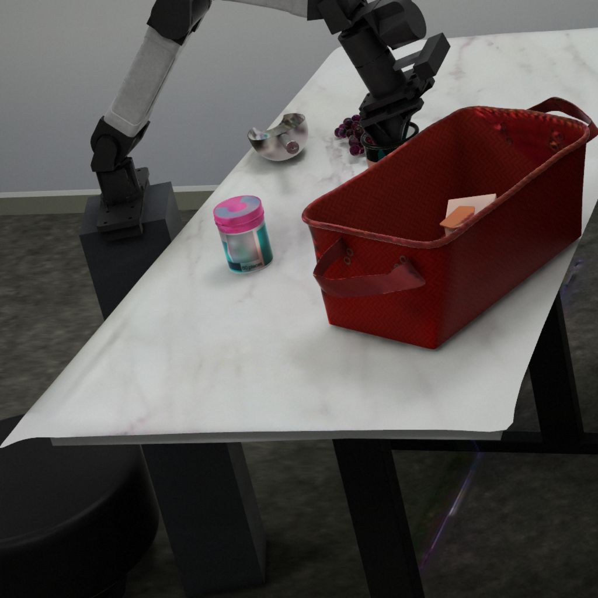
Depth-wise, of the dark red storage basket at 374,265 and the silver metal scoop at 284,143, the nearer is the dark red storage basket.
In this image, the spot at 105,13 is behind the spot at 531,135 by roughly 1.9 metres.
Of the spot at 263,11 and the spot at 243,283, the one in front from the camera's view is the spot at 243,283.
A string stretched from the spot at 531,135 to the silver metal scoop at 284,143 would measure 0.5 metres.
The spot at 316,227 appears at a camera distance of 2.7 metres.
